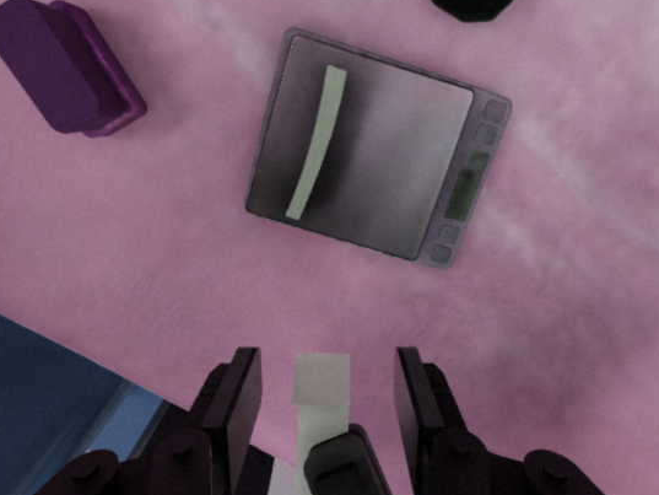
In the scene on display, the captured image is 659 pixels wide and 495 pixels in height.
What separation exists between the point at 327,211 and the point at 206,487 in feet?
0.484

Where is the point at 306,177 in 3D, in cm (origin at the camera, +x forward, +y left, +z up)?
(18.9, 1.1, 3.6)

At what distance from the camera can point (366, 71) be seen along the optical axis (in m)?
0.188

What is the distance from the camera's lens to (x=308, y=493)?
15.1cm

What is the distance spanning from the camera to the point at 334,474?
0.137m

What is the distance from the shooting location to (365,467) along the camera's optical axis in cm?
14.0

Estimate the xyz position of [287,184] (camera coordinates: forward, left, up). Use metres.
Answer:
(0.210, 0.022, 0.036)

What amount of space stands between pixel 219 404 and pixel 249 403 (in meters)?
0.017

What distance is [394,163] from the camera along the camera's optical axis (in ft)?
0.669

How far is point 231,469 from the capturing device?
0.354 feet

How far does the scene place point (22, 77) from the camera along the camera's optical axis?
6.83 inches

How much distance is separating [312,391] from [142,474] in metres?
0.051

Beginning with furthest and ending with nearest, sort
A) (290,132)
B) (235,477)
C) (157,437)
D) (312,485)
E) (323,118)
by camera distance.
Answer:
1. (157,437)
2. (290,132)
3. (323,118)
4. (312,485)
5. (235,477)

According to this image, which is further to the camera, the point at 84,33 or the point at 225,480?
the point at 84,33

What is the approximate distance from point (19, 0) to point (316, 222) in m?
0.169

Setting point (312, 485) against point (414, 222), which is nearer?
point (312, 485)

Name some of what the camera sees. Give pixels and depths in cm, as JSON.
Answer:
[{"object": "curved light green block", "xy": [325, 108], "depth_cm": 17.7}, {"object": "purple block", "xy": [79, 69], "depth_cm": 17.1}, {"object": "bent white strip", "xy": [331, 370], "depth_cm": 13.6}]

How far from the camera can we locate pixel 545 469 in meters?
0.086
